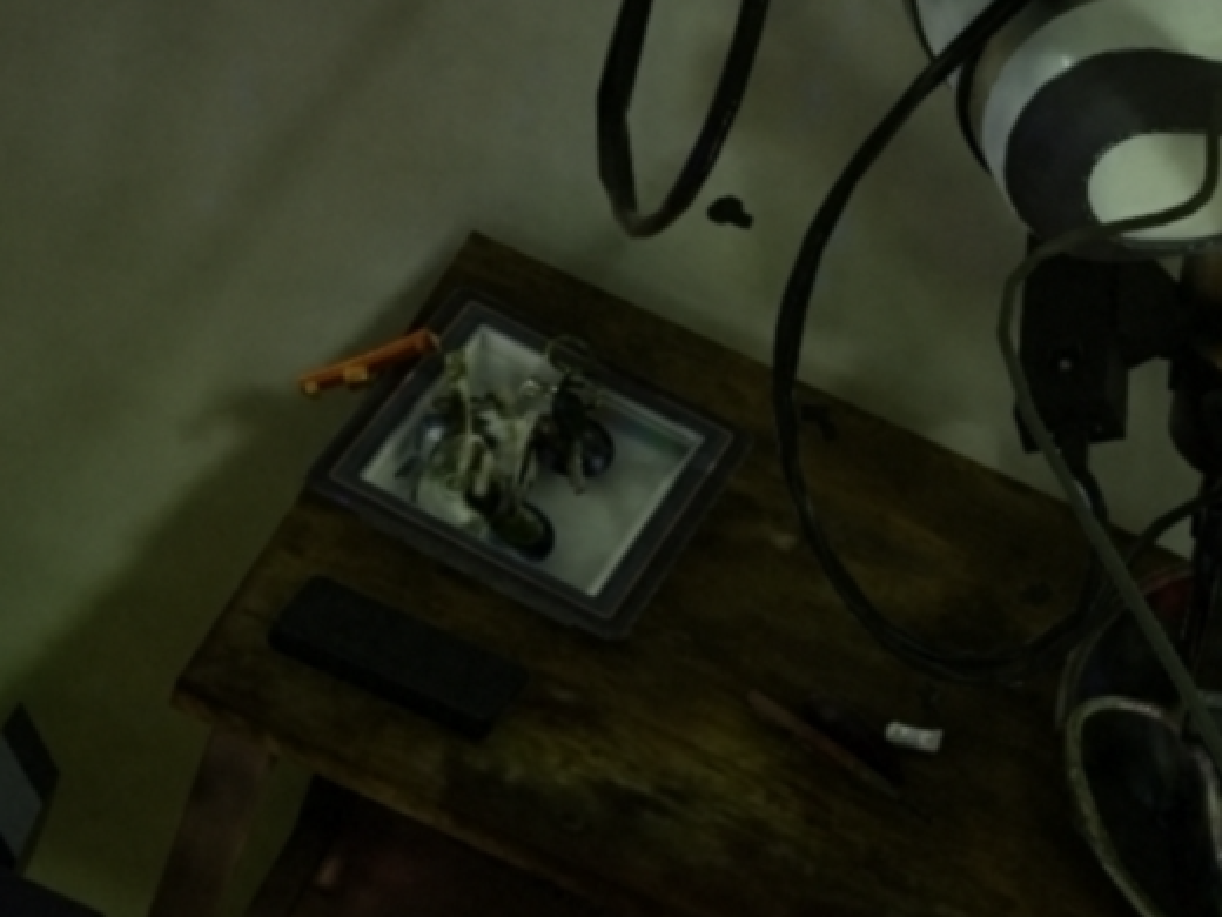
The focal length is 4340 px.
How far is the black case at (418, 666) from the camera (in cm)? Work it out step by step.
Actual span ≈ 9.6 cm
Opposite edges: (284, 605), (511, 708)
Span in pixels = √((511 - 284)² + (708 - 605)²) = 249 px
Distance = focal length × actual span / span in pixels = 4340 × 9.6 / 249 = 167.3 cm
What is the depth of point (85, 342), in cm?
201.7
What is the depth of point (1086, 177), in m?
1.506
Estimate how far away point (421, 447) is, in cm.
177.5
